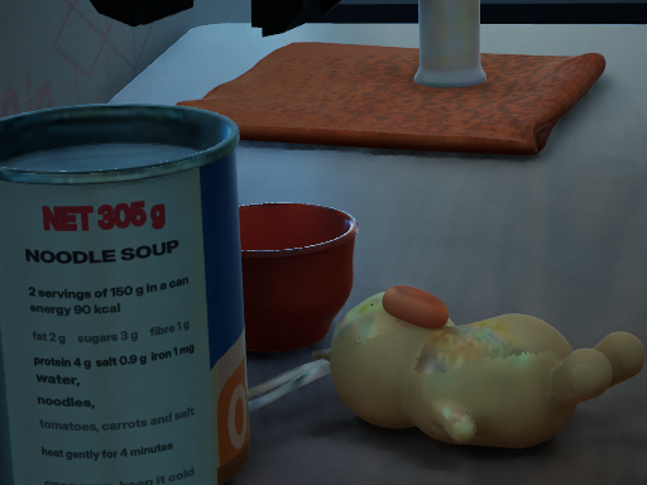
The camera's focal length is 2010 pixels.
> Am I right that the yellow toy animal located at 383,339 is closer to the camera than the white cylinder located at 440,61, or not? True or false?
True
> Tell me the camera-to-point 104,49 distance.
Roughly 84.1cm from the viewpoint.
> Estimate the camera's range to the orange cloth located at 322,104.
Estimated at 78.3cm.
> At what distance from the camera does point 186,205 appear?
Looks like 43.3cm.
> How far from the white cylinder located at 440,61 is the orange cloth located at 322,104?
Straight line: 5.4cm.
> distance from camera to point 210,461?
Estimated at 45.2cm.
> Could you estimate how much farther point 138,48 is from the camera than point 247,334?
Something like 36.2cm.
